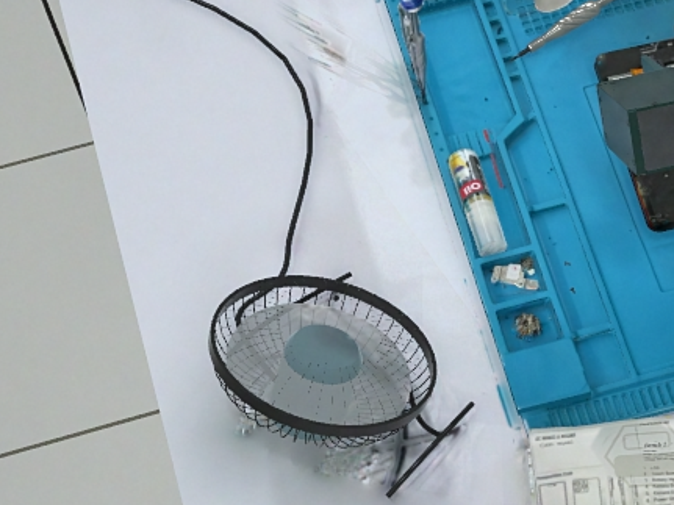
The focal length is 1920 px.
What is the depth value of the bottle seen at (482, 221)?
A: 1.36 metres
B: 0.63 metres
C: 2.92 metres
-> A
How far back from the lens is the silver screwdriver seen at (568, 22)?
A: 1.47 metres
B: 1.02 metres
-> A
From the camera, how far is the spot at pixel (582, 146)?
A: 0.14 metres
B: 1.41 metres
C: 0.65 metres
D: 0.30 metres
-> B
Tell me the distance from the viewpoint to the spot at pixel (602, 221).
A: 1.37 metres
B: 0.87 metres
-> A
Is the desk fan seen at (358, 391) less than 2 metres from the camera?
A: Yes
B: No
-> A
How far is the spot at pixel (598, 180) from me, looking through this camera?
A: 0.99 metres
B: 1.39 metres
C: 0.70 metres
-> B
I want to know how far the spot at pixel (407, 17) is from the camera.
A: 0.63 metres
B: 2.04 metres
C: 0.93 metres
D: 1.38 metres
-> D
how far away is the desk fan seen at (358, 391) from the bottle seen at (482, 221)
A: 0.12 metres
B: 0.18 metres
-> B
